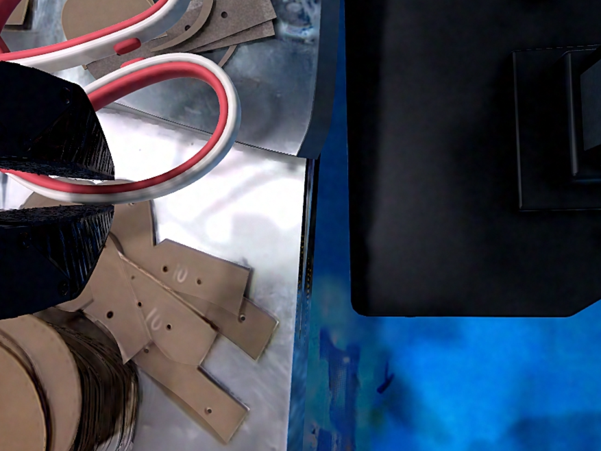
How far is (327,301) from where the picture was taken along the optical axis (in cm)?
108.0

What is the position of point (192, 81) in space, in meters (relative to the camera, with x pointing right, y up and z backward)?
(-0.077, 0.102, -0.338)

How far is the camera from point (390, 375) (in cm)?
105.5

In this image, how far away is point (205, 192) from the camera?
0.364 meters

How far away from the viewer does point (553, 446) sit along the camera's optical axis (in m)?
1.006

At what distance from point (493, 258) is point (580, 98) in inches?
10.26

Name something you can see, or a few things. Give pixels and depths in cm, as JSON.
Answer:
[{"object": "large shears", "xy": [51, 58], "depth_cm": 18.6}, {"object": "curved trimmings", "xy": [205, 11], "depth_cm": 32.9}]

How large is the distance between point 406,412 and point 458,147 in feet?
1.971

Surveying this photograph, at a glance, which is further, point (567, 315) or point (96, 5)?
point (567, 315)

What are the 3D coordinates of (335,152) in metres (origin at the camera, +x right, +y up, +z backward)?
(0.080, 0.166, -1.090)

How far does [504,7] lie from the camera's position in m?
0.770

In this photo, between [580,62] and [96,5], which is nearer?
[96,5]

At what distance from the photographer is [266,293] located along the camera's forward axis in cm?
35.0

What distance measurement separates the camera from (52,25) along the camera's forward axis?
0.351 m

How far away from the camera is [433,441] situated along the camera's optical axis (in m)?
1.038

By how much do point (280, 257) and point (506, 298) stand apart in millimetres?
532

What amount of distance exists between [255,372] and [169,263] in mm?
103

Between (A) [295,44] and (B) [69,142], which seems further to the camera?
(A) [295,44]
